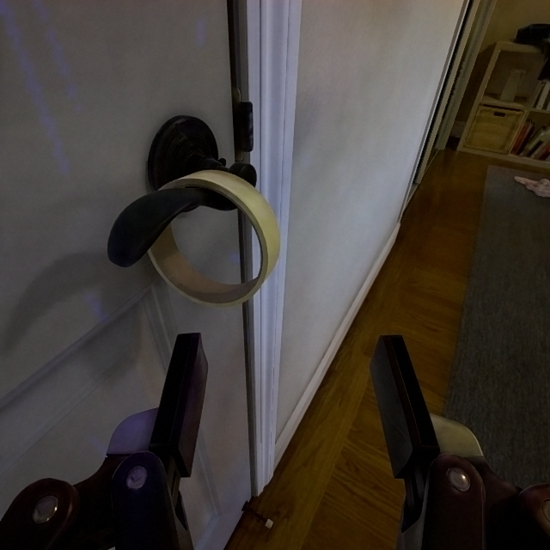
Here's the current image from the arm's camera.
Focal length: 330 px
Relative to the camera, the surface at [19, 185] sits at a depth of 5.9 inches.
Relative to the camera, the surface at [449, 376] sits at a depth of 45.7 inches.
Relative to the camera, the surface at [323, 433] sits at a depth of 39.4 inches.
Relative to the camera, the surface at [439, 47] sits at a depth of 40.6 inches.
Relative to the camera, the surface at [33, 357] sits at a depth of 7.3 inches.
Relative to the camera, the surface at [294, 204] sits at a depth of 16.9 inches.
